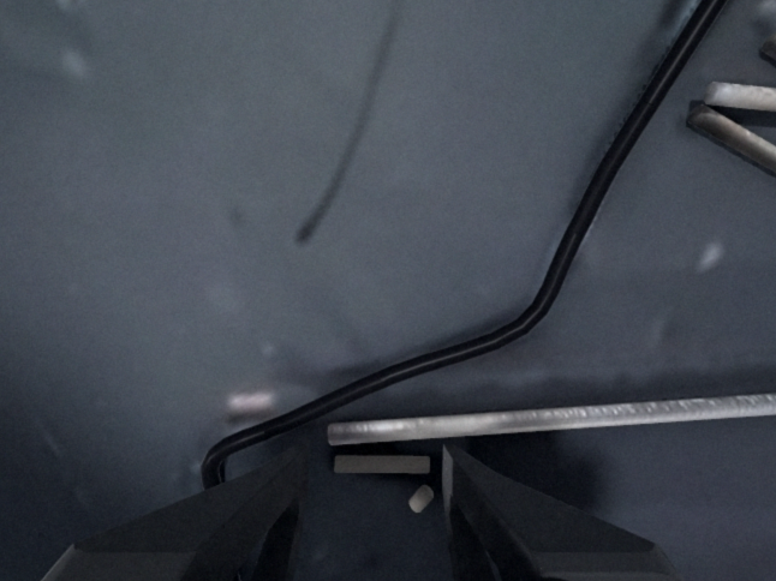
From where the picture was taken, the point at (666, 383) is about six inches away.
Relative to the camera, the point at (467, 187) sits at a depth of five inches.
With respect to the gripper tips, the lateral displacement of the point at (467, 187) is one inch to the right.
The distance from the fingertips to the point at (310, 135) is four inches.
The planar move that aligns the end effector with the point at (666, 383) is three inches to the right and one inch up.
